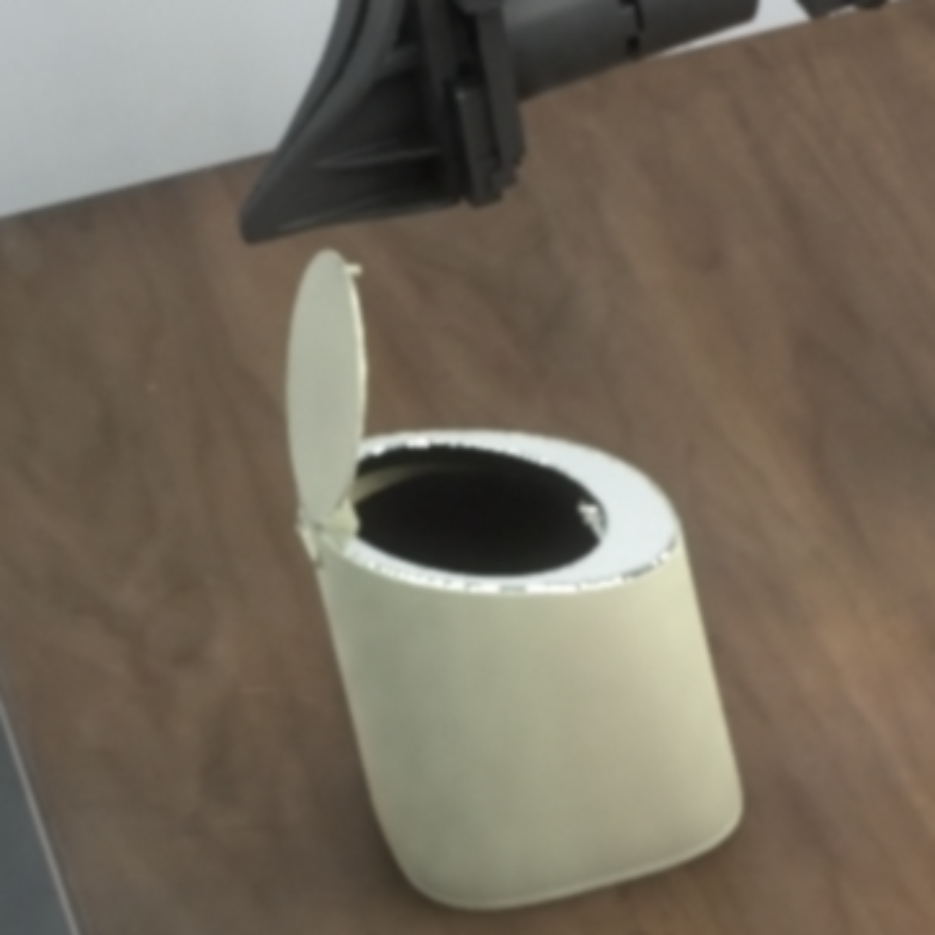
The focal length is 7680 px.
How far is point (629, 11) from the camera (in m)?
2.816
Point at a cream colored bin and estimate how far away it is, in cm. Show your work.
Location: (580, 781)
Edges: (324, 602), (671, 505)
Size in pixels = √((671 − 324)² + (602 − 505)²) = 360 px
True size ≈ 14.2 cm
Depth = focal length × true size ÷ size in pixels = 7680 × 14.2 ÷ 360 = 302.9 cm
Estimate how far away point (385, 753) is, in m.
2.930
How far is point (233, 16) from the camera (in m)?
3.436
